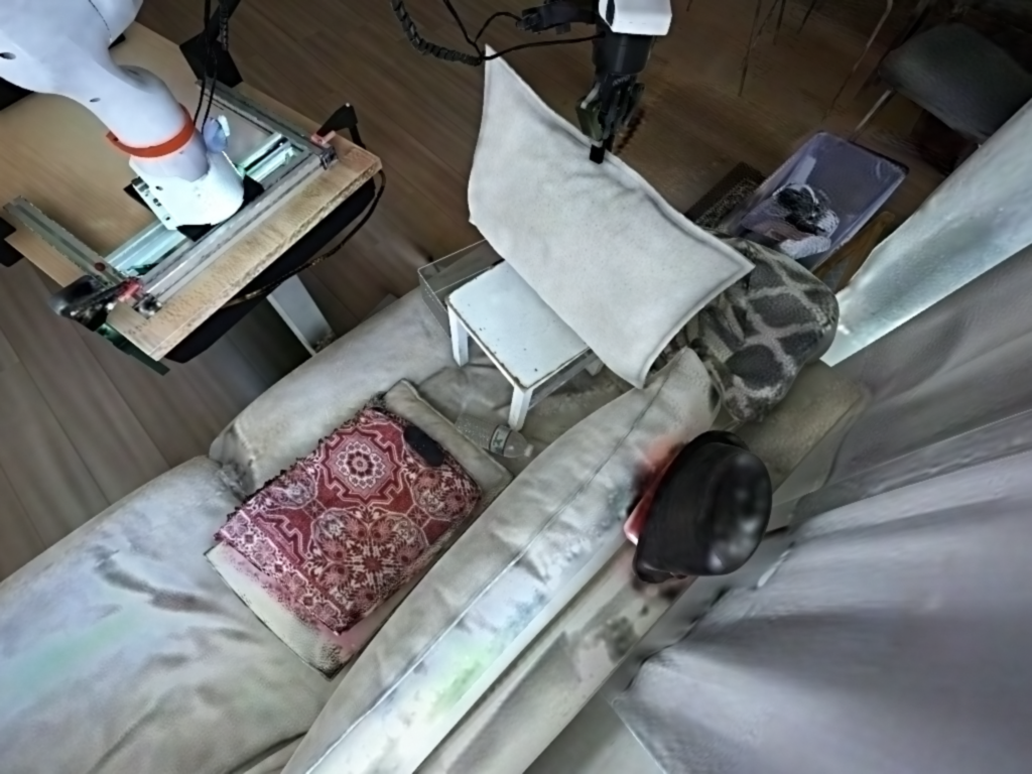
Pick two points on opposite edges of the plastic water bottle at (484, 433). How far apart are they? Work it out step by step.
Real size ≈ 17.9 cm
Opposite edges: (455, 422), (525, 449)
Size in pixels = √((525 − 455)² + (449 − 422)²) = 75 px
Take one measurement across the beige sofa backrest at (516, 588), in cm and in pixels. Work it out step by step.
Real size ≈ 19.9 cm
Opposite edges: (460, 537), (550, 620)
Size in pixels = √((550 − 460)² + (620 − 537)²) = 122 px
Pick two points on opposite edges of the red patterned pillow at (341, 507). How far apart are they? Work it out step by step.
Real size ≈ 36.0 cm
Opposite edges: (296, 457), (408, 581)
Size in pixels = √((408 − 296)² + (581 − 457)²) = 167 px
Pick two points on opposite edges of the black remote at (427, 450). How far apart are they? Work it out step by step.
Real size ≈ 11.4 cm
Opposite edges: (405, 428), (441, 464)
Size in pixels = √((441 − 405)² + (464 − 428)²) = 51 px
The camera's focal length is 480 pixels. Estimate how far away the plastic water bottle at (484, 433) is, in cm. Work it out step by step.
Distance from the camera = focal length × real size ÷ size in pixels = 480 × 17.9 ÷ 75 = 114.6 cm
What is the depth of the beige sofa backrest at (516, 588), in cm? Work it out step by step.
Distance from the camera = focal length × real size ÷ size in pixels = 480 × 19.9 ÷ 122 = 78.3 cm
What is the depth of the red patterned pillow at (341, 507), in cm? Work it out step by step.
Distance from the camera = focal length × real size ÷ size in pixels = 480 × 36.0 ÷ 167 = 103.5 cm
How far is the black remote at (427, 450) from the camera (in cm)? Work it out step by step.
Distance from the camera = focal length × real size ÷ size in pixels = 480 × 11.4 ÷ 51 = 107.3 cm
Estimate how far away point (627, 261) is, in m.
0.722
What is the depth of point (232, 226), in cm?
91.6
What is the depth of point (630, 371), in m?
0.841
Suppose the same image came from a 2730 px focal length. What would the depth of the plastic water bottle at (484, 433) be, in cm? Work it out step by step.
Distance from the camera = focal length × real size ÷ size in pixels = 2730 × 17.9 ÷ 75 = 651.6 cm
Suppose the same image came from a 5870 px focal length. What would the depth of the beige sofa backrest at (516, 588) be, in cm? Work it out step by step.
Distance from the camera = focal length × real size ÷ size in pixels = 5870 × 19.9 ÷ 122 = 957.5 cm
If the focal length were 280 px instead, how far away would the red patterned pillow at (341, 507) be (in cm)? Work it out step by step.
Distance from the camera = focal length × real size ÷ size in pixels = 280 × 36.0 ÷ 167 = 60.4 cm
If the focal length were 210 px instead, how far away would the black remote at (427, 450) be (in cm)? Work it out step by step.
Distance from the camera = focal length × real size ÷ size in pixels = 210 × 11.4 ÷ 51 = 46.9 cm
